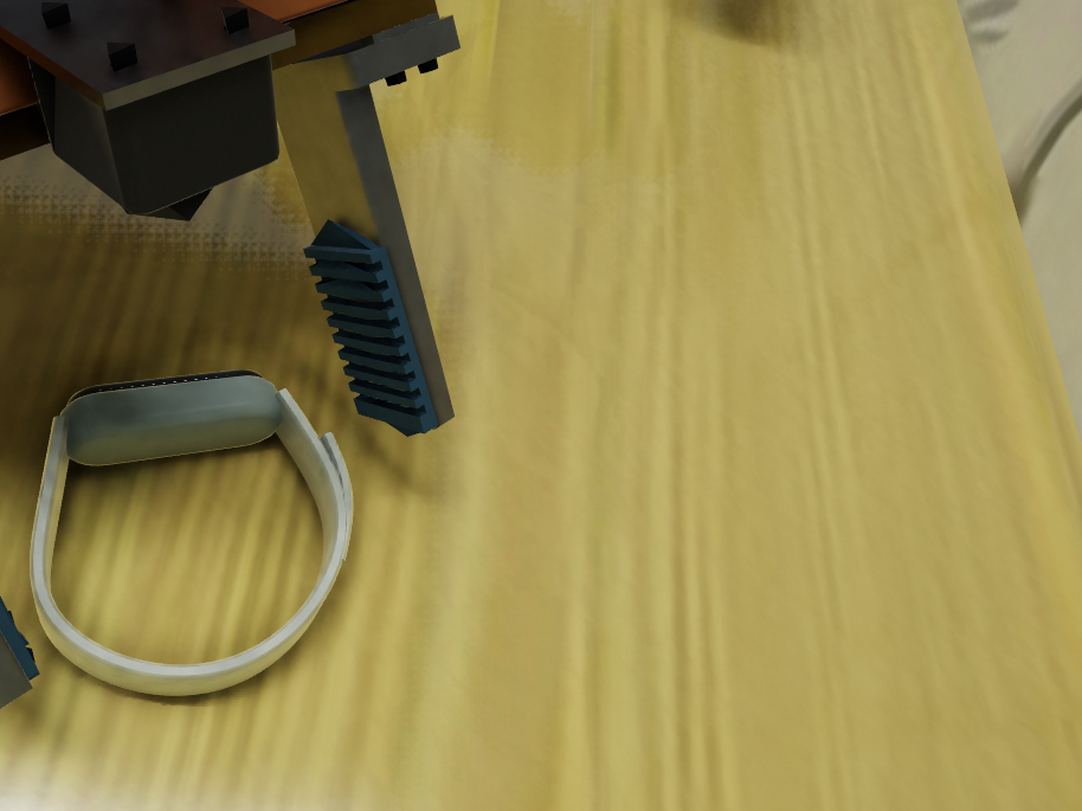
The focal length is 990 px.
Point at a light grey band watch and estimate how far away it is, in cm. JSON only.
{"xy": [133, 407], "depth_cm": 20.8}
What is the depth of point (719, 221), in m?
0.31
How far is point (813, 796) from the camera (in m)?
0.22
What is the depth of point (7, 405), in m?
0.22
